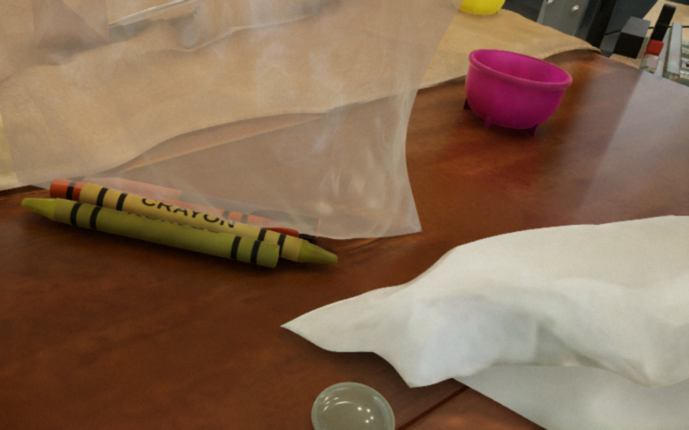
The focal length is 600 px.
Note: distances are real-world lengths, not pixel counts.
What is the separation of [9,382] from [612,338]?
0.147 metres

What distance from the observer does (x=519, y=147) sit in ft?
1.074

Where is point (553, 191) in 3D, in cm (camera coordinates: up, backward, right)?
(1.1, -28.6, 9.9)

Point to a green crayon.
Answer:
(126, 226)

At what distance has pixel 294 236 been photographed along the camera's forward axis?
0.206m

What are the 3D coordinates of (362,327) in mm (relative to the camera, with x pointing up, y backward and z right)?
(-31, -168, 5)

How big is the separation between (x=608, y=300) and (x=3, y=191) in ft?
0.648

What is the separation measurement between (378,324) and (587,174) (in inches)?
7.59

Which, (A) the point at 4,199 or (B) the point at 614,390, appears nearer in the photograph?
(B) the point at 614,390

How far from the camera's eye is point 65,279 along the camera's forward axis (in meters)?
0.176

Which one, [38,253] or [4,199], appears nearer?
[38,253]

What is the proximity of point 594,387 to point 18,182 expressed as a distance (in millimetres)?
198

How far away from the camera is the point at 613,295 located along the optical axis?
0.530 feet

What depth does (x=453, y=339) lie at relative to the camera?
0.509 feet

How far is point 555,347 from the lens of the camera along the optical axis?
15.1cm

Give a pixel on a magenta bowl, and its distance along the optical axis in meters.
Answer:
[512,99], 0.326 meters

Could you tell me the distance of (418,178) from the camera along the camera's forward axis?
273mm

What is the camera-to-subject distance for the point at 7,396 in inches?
5.46

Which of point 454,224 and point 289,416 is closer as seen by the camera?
point 289,416
